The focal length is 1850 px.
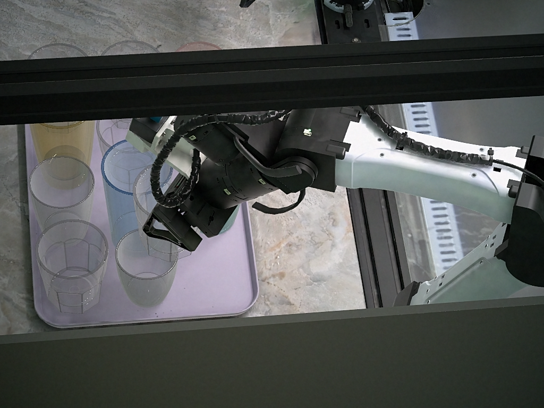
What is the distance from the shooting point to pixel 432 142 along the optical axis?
180.9cm

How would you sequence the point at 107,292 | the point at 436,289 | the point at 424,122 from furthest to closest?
the point at 424,122, the point at 107,292, the point at 436,289

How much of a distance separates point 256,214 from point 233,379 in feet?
3.779

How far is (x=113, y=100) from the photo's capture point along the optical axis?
1.164 m

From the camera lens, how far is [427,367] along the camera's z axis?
1.154 metres

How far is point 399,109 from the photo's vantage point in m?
2.393

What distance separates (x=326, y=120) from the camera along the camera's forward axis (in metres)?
1.825

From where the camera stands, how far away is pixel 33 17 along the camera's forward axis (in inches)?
96.67

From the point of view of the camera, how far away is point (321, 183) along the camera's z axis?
1.837 metres

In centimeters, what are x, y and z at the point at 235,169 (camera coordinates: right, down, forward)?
(-3.8, -3.5, 188.9)

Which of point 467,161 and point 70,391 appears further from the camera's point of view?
point 467,161

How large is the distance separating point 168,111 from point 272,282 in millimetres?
1061

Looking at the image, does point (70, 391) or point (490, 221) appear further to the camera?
point (490, 221)

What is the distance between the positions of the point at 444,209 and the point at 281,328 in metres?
1.226

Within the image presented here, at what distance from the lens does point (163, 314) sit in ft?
7.174

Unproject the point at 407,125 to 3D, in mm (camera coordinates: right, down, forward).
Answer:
(174, -101, 2378)

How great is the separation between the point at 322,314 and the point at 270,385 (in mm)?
77

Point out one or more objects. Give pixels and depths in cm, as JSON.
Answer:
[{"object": "clear glass", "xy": [64, 177], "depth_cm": 222.0}]
